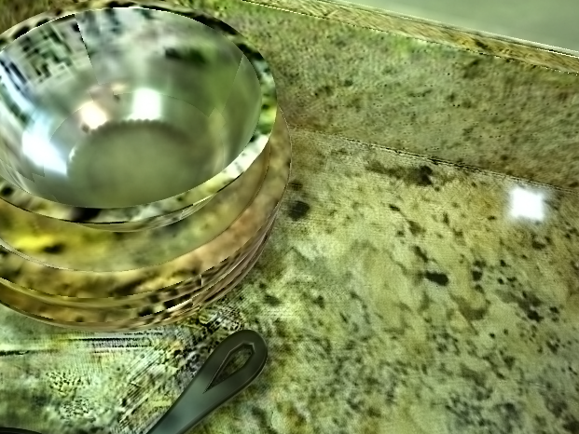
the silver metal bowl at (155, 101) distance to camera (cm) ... 26
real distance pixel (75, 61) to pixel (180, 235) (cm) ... 11
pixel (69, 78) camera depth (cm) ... 24
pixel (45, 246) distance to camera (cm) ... 22
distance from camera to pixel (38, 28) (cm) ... 22
